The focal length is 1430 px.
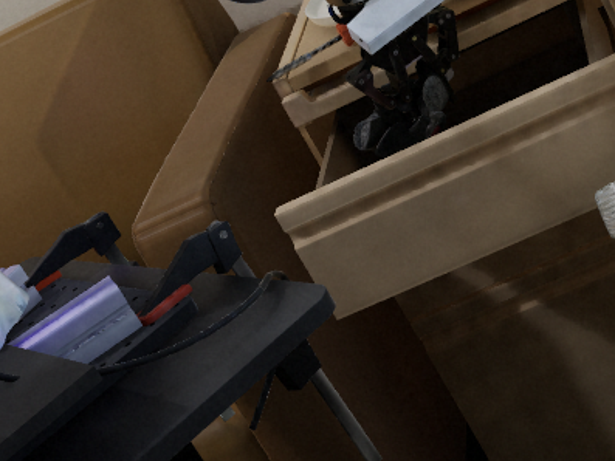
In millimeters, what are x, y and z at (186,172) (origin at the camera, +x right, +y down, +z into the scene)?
(-140, -68, 1683)

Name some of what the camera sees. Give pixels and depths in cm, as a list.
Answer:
- cord [209,330]: 106.1 cm

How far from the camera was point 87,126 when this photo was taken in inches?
85.44

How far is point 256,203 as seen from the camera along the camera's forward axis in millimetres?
1698

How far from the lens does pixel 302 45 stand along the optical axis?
1.773 m

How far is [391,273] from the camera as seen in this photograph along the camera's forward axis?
1503 mm

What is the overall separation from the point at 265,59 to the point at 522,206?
63.9 centimetres

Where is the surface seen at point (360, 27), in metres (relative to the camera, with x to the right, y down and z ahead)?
(0.052, -0.201, 1.407)

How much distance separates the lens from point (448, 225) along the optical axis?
1471mm

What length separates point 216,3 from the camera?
7.310 feet

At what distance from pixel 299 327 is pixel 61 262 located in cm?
40.9

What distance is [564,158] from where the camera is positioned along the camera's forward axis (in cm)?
142.5

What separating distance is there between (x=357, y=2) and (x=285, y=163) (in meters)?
0.439

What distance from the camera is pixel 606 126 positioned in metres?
1.404
